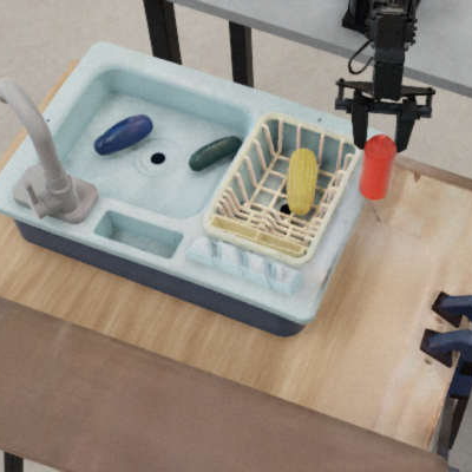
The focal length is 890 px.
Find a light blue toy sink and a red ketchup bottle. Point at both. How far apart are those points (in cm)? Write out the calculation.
Light blue toy sink: at (109, 224), depth ≈ 99.4 cm
Red ketchup bottle: at (371, 172), depth ≈ 94.4 cm
Gap in the image plane ≈ 29.6 cm
Depth gap = 99.4 − 94.4 = 5.0 cm
Distance = √(gap in the image plane² + depth gap²) = √(29.6² + 5.0²) = 30.0 cm
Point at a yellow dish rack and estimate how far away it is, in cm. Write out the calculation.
Pixel: (237, 235)
Opposite edges: (233, 163), (334, 211)
Size in the image = √((334 − 233)² + (211 − 163)²) = 112 px
True size ≈ 13.0 cm
Depth = focal length × true size / size in the image = 890 × 13.0 / 112 = 103.3 cm
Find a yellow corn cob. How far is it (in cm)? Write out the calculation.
Pixel: (297, 203)
Opposite edges: (286, 179), (316, 183)
Size in the image = √((316 − 286)² + (183 − 179)²) = 30 px
True size ≈ 3.5 cm
Depth = focal length × true size / size in the image = 890 × 3.5 / 30 = 103.8 cm
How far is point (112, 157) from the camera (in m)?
1.083
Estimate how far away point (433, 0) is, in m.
1.317
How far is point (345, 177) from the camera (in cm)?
100.6
